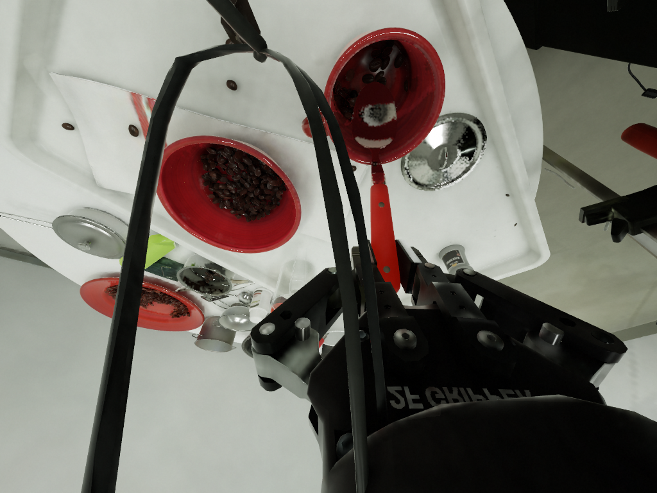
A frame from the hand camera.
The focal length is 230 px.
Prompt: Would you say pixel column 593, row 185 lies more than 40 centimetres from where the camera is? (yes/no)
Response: No.

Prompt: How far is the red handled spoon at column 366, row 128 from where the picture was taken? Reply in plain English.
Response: About 21.6 centimetres.

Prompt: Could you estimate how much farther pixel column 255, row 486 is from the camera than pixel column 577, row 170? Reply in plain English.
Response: Close to 41.2 centimetres.

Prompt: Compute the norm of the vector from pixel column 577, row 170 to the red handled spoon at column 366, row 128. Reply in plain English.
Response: They're about 26.0 centimetres apart.

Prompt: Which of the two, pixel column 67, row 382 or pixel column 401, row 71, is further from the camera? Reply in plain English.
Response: Probably pixel column 67, row 382.

